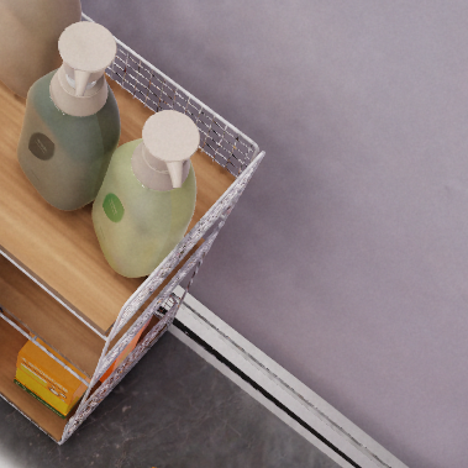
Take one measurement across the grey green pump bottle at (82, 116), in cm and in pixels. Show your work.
Physical size ≈ 7.6 cm
Opposite edges: (26, 105), (120, 124)
Apparent size = sqrt((120 - 26)^2 + (124 - 105)^2) = 96 px
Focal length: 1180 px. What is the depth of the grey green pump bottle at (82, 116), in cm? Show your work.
Depth = focal length * physical size / apparent size = 1180 * 7.6 / 96 = 93.4 cm
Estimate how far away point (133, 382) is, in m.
1.38
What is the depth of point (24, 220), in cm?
98.8
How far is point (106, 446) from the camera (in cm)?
134.6
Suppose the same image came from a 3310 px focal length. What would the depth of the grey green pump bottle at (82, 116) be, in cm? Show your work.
Depth = focal length * physical size / apparent size = 3310 * 7.6 / 96 = 262.0 cm
